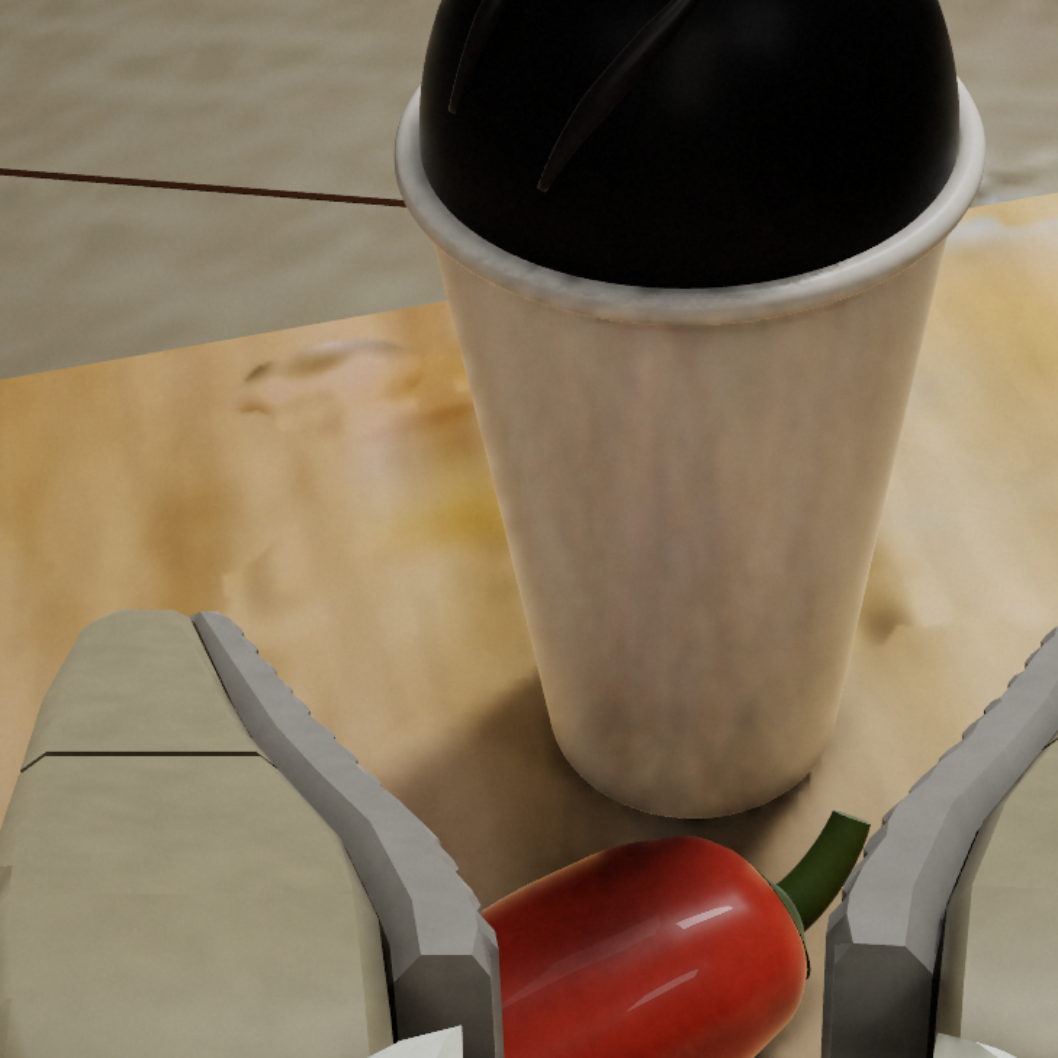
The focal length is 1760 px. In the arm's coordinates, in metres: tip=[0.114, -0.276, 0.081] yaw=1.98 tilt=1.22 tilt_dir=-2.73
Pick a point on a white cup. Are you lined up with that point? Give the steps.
White cup: pixel (749, 537)
Spot straight below the gripper: (665, 969)
Offset right in the image ≈ 0.015 m
Offset up in the image ≈ 0.053 m
Image right, in the arm's axes = (cos(yaw), sin(yaw)) = (cos(1.98), sin(1.98)) = (-0.398, 0.917)
Image up, in the arm's axes = (-sin(yaw), cos(yaw)) = (-0.917, -0.398)
Move = offset right × image right + offset up × image up = 0.015 × (-0.398, 0.917) + 0.053 × (-0.917, -0.398) = (-0.055, -0.007) m
Goal = tip + move = (0.114, -0.276) + (-0.055, -0.007) = (0.059, -0.283) m
Distance to move = √((-0.055)² + (-0.007)²) = 0.055 m
Lined up (within 0.02 m)? 0.055 ≥ 0.02, so no
